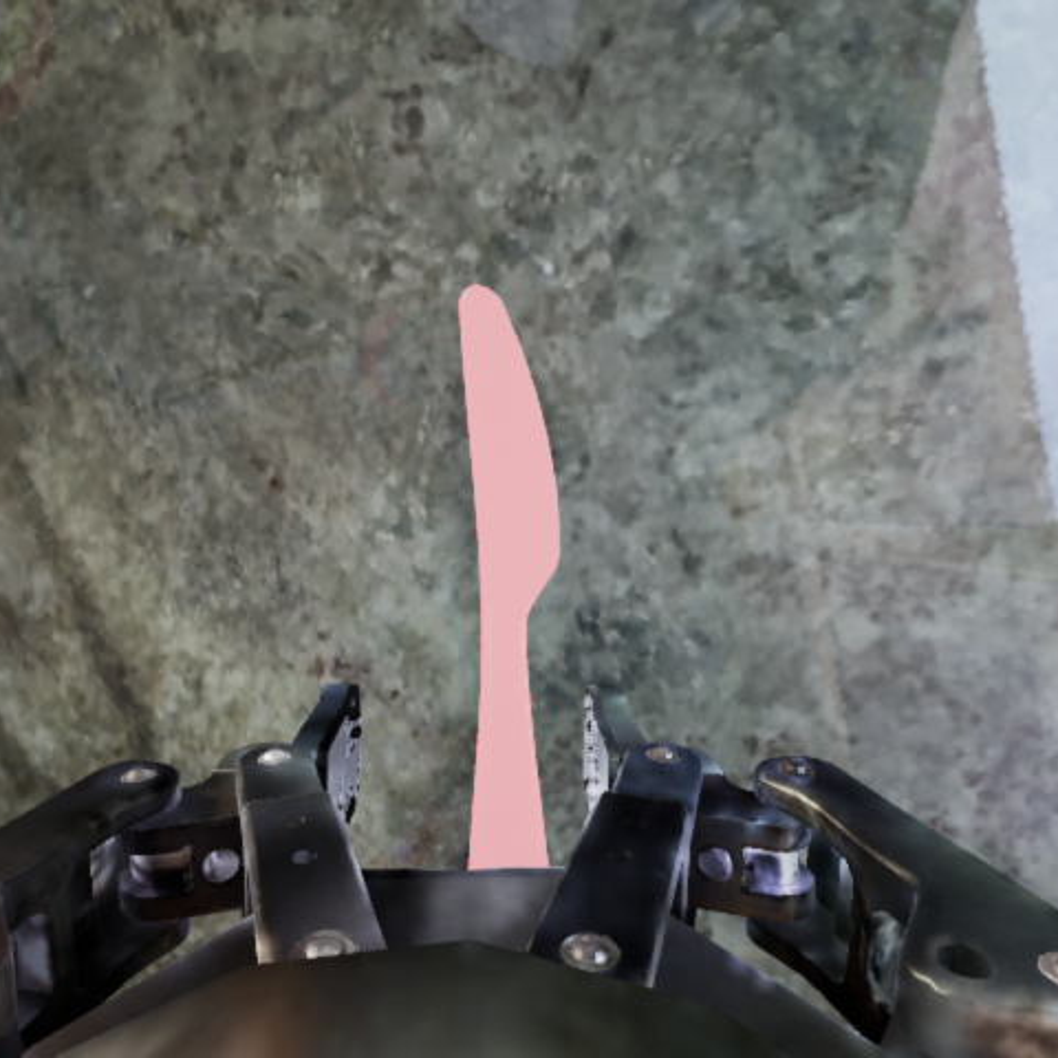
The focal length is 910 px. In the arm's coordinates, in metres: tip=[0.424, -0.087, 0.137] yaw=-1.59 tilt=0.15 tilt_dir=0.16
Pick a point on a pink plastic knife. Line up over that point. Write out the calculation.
Pink plastic knife: at (508, 391)
Where the gripper would land: (481, 691)
Gap right in the image ~ 0.007 m
Gap up in the image ~ 0.074 m
Image right, in the arm's axes = (cos(yaw), sin(yaw)) = (cos(-1.59), sin(-1.59)) = (-0.019, -1.000)
Image up, in the arm's axes = (-sin(yaw), cos(yaw)) = (1.000, -0.019)
Move = gap right * image right + gap up * image up = 0.007 * (-0.019, -1.000) + 0.074 * (1.000, -0.019) = (0.074, -0.008) m
Target = tip + move = (0.424, -0.087) + (0.074, -0.008) = (0.498, -0.095) m
Distance to move = sqrt(0.074**2 + (-0.008)**2) = 0.074 m
Lined up before moving (within 0.02 m)? 0.074 >= 0.02, so no
